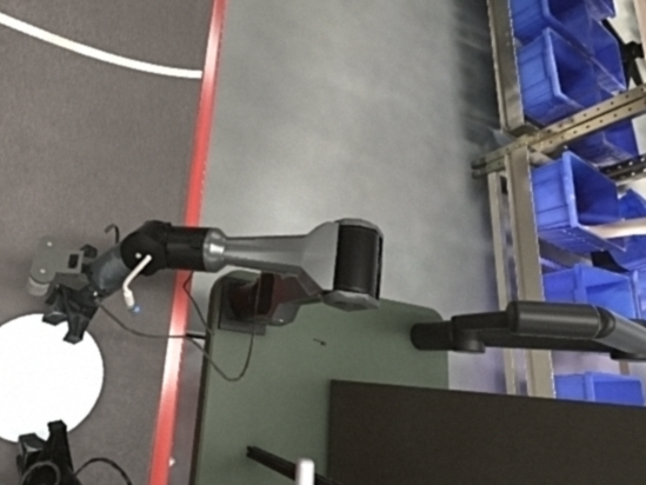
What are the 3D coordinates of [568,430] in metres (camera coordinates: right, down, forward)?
(0.272, 0.228, 0.584)

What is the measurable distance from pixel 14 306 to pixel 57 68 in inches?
17.51

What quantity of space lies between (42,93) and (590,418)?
933 mm

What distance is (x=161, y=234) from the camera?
48.7 cm

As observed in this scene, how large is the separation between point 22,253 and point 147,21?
54.6 centimetres

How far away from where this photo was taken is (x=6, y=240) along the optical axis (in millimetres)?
581

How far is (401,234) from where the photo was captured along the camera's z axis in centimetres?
229.4

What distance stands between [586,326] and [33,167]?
0.93 m

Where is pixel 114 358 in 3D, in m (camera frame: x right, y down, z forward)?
(-0.360, 0.200, 0.642)

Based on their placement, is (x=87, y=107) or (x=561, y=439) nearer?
(x=561, y=439)

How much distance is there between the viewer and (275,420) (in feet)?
2.83

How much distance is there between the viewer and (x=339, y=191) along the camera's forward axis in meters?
2.12

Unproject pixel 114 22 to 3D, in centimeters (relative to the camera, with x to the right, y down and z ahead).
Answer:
(-42.6, -43.8, 78.8)

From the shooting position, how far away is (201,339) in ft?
4.20

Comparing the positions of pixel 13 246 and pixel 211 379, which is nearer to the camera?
pixel 13 246

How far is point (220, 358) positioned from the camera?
2.697ft

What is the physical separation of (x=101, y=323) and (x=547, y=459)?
65.4 cm

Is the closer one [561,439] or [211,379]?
[561,439]

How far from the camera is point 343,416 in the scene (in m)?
0.89

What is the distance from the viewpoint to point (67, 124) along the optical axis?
2.248ft

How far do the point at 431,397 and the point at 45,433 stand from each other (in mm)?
617
